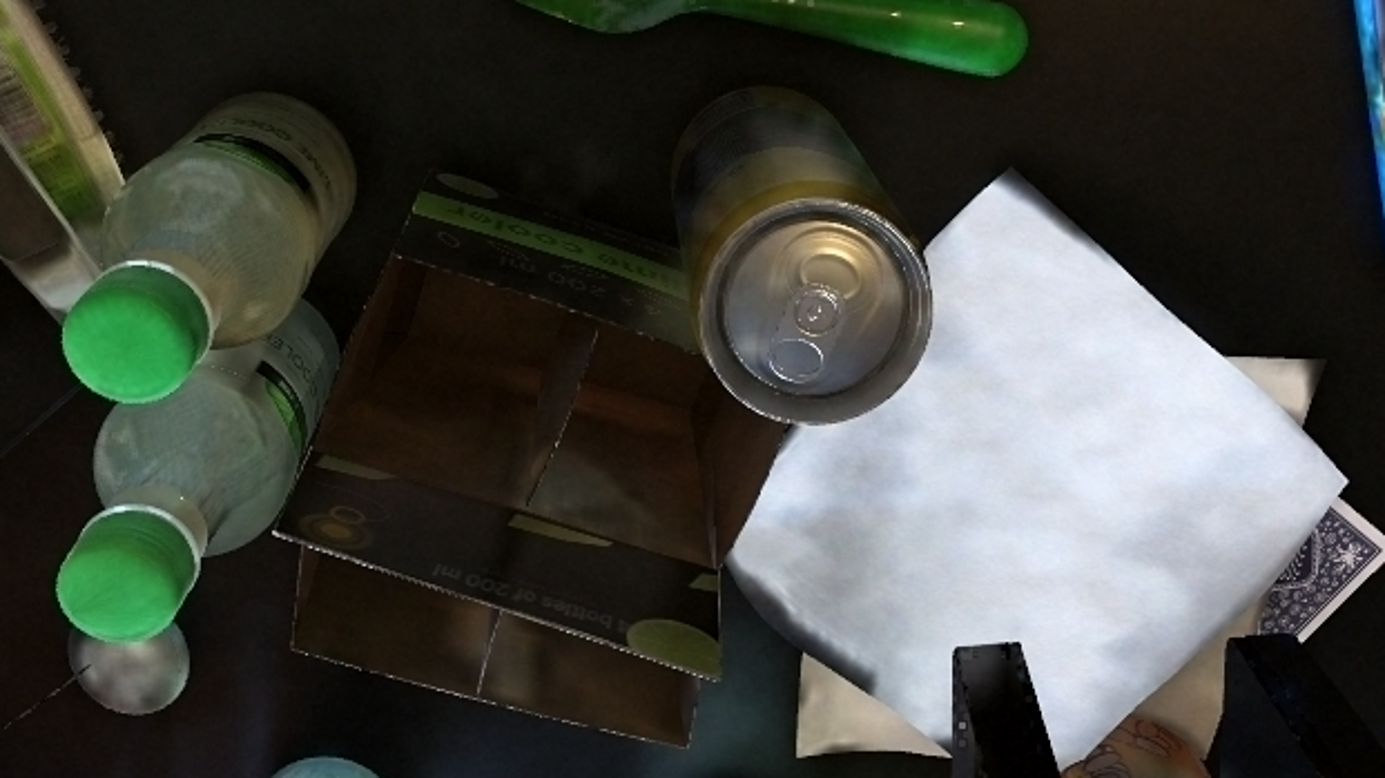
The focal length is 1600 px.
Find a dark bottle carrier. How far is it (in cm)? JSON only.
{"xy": [438, 493], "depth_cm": 40.3}
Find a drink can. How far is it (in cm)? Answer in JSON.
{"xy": [819, 253], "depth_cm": 36.5}
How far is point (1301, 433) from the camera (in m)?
0.540
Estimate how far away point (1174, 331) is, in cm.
52.3
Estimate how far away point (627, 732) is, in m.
0.445
